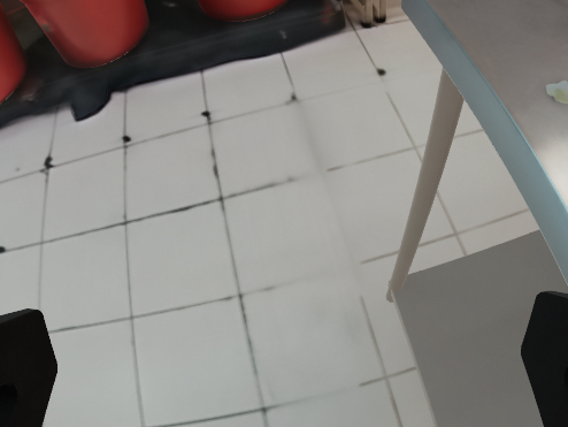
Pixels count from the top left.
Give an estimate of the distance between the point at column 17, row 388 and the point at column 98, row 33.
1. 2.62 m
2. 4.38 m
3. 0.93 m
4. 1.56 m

4.

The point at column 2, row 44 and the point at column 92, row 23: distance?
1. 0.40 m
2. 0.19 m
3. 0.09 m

1.

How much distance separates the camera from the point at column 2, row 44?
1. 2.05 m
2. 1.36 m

2.

